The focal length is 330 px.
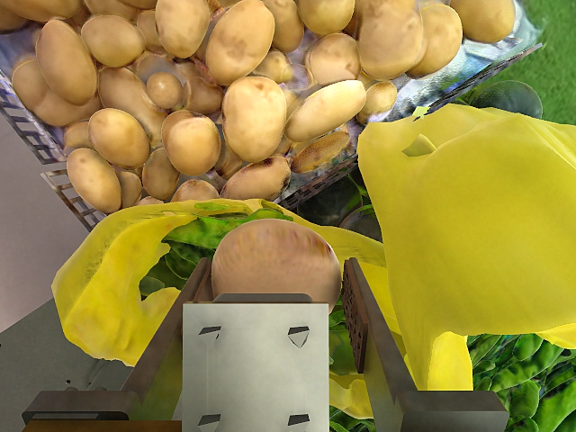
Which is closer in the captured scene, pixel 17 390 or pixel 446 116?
pixel 446 116

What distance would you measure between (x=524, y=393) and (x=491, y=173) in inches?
18.37

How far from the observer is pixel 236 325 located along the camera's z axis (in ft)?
0.204

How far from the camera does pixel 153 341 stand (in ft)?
0.374

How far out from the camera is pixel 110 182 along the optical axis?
453mm

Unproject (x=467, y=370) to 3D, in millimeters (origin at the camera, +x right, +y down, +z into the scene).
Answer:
(103, 89, 191)

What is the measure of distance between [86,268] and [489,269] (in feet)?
1.019

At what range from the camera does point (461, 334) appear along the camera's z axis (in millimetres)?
161

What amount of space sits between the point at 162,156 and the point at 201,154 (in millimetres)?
71

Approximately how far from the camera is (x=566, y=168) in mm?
168

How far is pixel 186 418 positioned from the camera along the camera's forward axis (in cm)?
6.2

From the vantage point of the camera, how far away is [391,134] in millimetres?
405

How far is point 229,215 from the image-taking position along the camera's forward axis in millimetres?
427

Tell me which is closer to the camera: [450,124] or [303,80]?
[450,124]

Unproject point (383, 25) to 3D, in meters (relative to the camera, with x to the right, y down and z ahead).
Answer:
(0.122, -0.243, 0.425)

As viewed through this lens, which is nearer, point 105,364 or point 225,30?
point 225,30

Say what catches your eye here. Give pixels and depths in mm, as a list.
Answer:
- potato (247, 48): 416 mm
- long green pepper (551, 418): 482 mm

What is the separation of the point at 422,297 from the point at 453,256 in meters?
0.038
